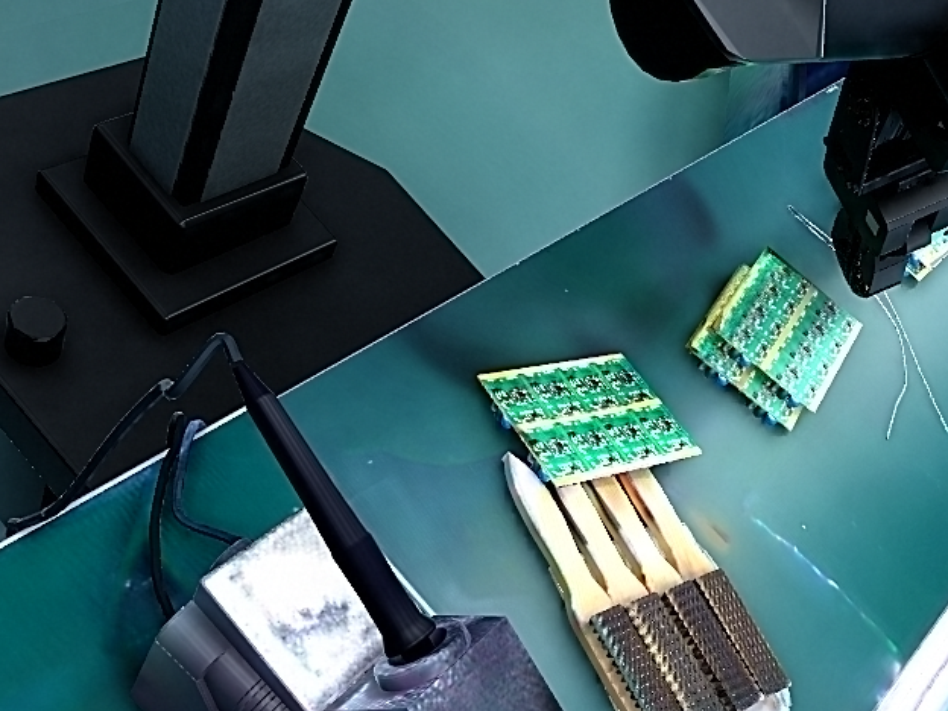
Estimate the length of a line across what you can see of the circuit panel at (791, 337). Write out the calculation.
Actual size ≈ 9.8 cm
Edge pixels: (735, 290), (835, 374)
Size in the image = √((835 − 735)² + (374 − 290)²) = 131 px
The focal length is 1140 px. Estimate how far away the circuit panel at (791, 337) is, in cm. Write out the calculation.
Depth = focal length × actual size / size in the image = 1140 × 9.8 / 131 = 85.3 cm
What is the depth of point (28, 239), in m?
1.18
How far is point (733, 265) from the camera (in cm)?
91.5
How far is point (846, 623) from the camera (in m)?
0.77
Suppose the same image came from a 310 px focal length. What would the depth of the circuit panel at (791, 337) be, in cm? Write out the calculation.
Depth = focal length × actual size / size in the image = 310 × 9.8 / 131 = 23.2 cm
